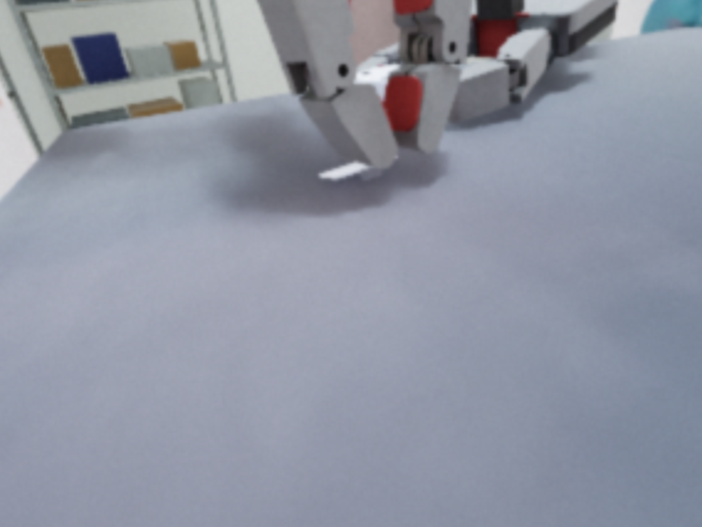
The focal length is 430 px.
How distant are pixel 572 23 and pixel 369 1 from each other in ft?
0.953

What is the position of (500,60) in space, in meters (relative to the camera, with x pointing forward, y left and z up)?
(0.333, -0.121, 0.167)

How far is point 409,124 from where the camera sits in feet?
0.784

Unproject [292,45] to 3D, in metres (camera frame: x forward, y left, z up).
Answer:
(0.194, 0.027, 0.105)

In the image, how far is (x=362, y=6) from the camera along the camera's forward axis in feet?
1.841

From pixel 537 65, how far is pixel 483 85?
72 millimetres

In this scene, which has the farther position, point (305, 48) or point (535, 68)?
point (535, 68)

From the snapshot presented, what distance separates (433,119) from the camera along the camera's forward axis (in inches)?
9.47

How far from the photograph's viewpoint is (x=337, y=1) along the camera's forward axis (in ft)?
0.600

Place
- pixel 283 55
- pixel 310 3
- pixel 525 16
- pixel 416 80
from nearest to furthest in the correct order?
pixel 310 3, pixel 283 55, pixel 416 80, pixel 525 16

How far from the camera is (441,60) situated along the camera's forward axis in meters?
0.231

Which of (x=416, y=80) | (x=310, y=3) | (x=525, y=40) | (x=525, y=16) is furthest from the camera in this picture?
(x=525, y=16)

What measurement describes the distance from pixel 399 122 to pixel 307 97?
0.057m

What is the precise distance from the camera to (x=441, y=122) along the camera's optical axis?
24.4 centimetres

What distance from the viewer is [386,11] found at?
0.581 metres

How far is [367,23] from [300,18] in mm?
463

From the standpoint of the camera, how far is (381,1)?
1.867 ft

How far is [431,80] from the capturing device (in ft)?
0.753

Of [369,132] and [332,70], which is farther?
[369,132]

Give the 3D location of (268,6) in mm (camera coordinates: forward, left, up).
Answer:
(191, 39, 122)

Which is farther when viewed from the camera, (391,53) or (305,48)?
(391,53)

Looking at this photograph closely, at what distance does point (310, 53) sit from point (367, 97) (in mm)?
38

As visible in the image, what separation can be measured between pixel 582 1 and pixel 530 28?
0.069 m
